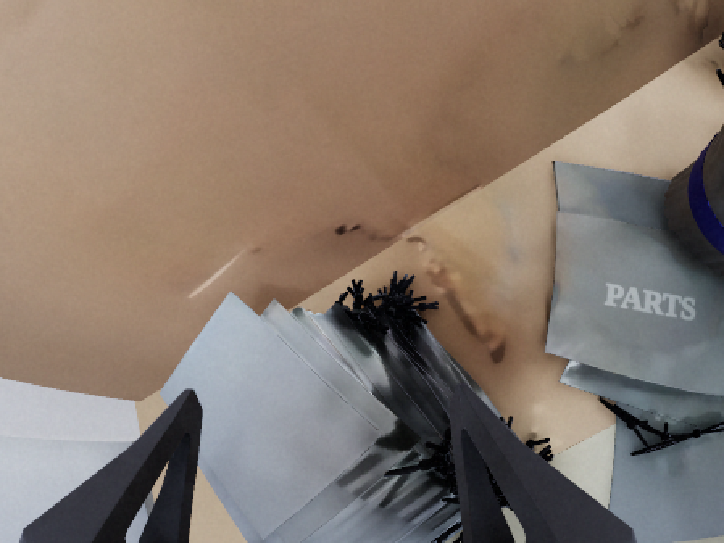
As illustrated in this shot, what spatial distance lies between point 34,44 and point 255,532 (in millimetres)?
380

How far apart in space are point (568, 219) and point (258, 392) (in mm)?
315

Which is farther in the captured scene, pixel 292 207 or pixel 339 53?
pixel 292 207

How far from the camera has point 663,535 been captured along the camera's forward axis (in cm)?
20.1

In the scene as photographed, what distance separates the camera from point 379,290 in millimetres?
396

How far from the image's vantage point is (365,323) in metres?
0.294

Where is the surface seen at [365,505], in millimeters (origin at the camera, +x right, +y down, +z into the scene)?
(5, 162, 228)

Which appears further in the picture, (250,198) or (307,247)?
(307,247)

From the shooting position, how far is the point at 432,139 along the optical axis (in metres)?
0.307

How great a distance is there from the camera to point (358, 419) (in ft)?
0.793

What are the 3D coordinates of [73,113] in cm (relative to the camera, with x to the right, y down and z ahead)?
(-17.7, -10.1, 17.2)

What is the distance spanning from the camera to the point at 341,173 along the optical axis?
30.5cm

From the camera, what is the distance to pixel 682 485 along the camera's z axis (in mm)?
209

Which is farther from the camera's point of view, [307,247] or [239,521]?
[307,247]

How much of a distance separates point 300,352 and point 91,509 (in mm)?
225

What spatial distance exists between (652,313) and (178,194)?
0.399m

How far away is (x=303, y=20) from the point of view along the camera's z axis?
0.630 ft
